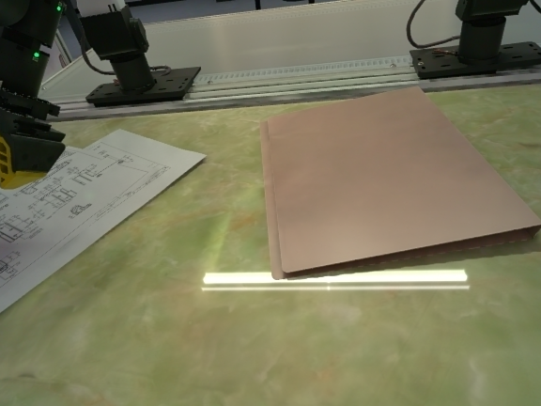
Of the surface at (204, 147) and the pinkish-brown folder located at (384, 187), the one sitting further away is the surface at (204, 147).
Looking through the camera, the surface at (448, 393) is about 24.2 cm away.
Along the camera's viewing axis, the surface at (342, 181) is 41.5 cm out.
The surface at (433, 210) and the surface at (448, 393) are 16.9 cm apart.
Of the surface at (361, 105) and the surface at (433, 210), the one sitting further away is the surface at (361, 105).
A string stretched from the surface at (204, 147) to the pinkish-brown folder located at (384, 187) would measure 27.4 cm.
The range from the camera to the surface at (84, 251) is 41.1 cm.
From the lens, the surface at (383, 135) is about 46.7 cm away.
